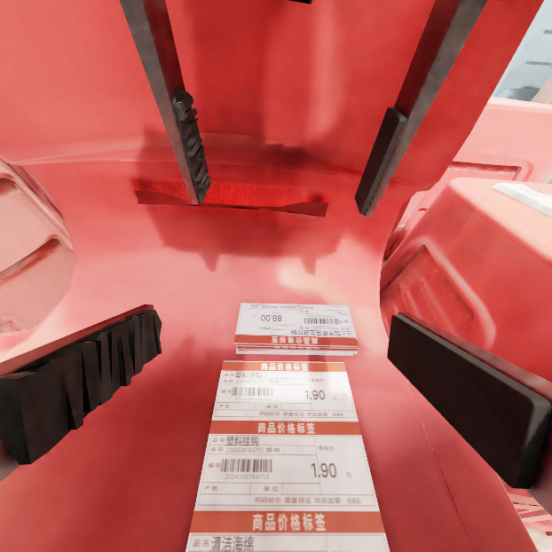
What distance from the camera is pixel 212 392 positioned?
0.476ft

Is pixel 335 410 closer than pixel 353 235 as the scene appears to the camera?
Yes

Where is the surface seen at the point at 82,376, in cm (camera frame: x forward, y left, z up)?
(5.3, 4.9, -2.6)

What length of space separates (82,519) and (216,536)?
0.217ft

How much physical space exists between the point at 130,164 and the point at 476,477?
0.320m

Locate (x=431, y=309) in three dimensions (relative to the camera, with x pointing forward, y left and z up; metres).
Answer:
(0.265, -0.199, -0.042)

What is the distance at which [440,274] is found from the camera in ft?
0.860

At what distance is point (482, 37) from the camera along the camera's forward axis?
0.356 feet

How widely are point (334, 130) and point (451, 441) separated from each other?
23.1cm

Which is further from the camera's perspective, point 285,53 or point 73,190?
point 73,190

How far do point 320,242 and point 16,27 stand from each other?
0.247m

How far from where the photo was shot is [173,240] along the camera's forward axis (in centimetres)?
22.4

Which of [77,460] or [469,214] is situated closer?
[77,460]

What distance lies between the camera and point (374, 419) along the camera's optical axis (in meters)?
0.135

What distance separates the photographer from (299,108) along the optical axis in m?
0.167

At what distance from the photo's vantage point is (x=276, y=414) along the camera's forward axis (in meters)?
0.133

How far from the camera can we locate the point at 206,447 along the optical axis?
0.122m
